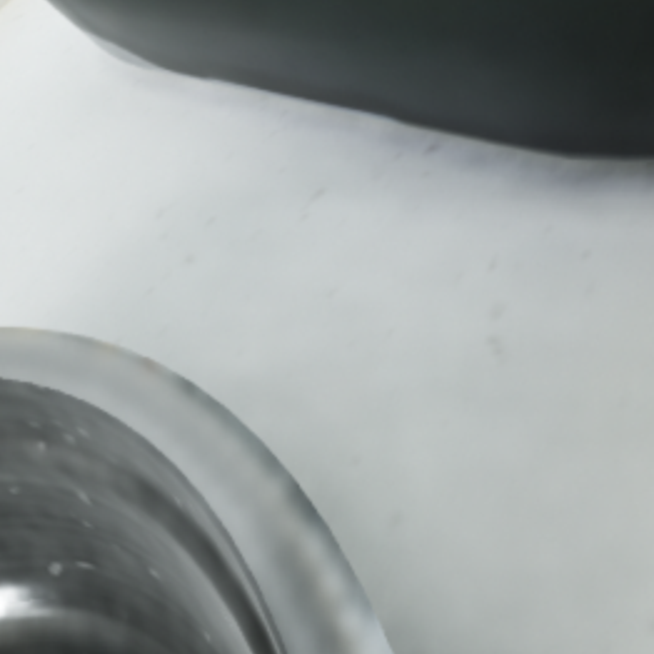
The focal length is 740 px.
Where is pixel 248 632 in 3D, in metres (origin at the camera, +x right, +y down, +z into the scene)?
(-0.010, 0.038, 0.094)

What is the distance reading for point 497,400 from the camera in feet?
0.523

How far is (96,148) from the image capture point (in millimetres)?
274

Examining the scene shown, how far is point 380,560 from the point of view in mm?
143

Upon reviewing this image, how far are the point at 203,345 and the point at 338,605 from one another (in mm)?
123

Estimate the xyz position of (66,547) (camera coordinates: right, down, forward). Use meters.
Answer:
(-0.051, 0.042, 0.140)

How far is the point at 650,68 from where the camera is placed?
0.489 feet

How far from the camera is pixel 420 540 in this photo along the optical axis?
0.473 feet

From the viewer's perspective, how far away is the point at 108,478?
11.5cm

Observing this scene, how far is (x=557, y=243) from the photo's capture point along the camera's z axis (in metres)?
0.183

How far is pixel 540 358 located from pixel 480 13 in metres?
0.072

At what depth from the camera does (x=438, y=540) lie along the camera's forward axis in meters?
0.143

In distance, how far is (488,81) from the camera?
169 millimetres

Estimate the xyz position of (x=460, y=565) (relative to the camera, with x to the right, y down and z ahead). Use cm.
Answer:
(2.3, 4.3, 13.9)

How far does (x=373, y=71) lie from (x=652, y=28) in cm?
7.1
